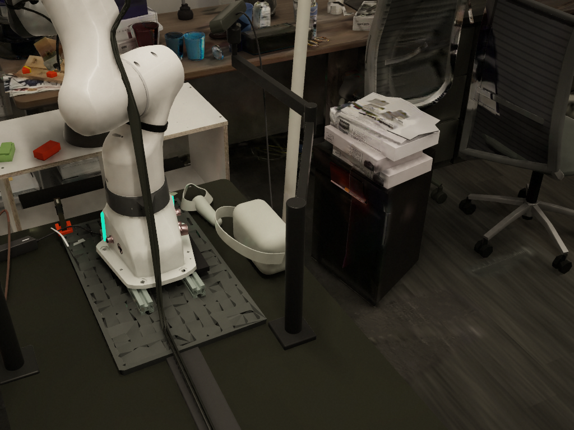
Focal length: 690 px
Okay, the flat carton at (375, 159) versus the headset at (266, 239): which one's closer to the camera?
The headset.
I'm trying to figure out how much farther back the black box at (376, 219) is than the red toy brick at (49, 146). Any idea? Give it in metres. Round it.
0.6 meters.
Is the camera closer to the green toy brick at (7, 148) than to the printed sheet at (407, 122)?
Yep.
How far from the camera would you say the controller at (204, 205) is? Give it in metres. Round it.
1.5 meters.
